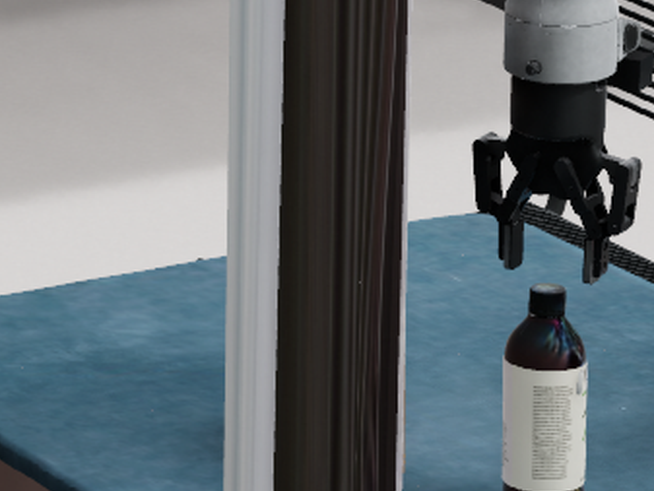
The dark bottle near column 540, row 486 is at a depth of 417 cm.
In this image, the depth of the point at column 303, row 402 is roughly 346 cm.
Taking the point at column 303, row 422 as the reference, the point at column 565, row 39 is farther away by 57 cm.
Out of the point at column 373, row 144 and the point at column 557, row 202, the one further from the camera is the point at column 557, row 202.
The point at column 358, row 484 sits 370 cm from the camera.
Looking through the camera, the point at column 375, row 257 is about 369 cm away.
